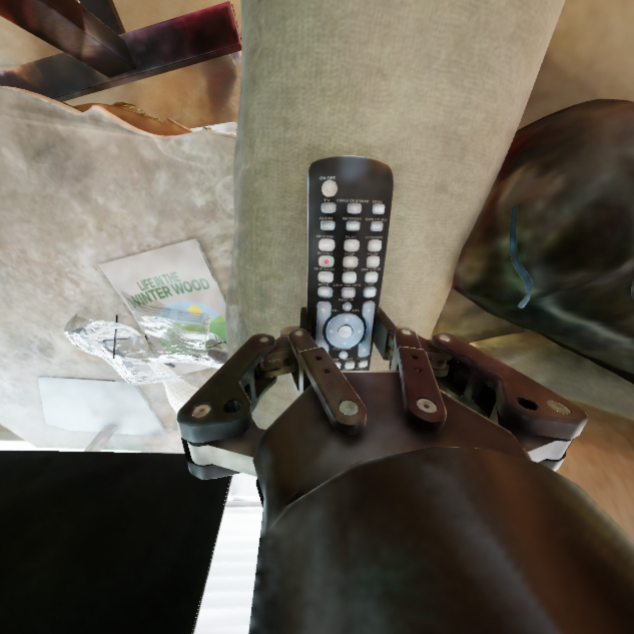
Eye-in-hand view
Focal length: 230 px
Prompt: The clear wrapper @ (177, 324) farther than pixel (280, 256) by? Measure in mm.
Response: 107mm

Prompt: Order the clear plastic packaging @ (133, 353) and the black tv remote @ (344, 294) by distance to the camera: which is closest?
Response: The black tv remote

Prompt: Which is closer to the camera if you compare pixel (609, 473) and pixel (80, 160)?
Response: Pixel (80, 160)

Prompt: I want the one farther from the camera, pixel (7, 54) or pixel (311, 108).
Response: Pixel (7, 54)

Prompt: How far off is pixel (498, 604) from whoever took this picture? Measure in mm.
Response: 28mm

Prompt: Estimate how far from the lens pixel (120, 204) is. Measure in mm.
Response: 282mm

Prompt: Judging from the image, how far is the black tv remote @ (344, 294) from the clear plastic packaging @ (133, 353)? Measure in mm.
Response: 372mm

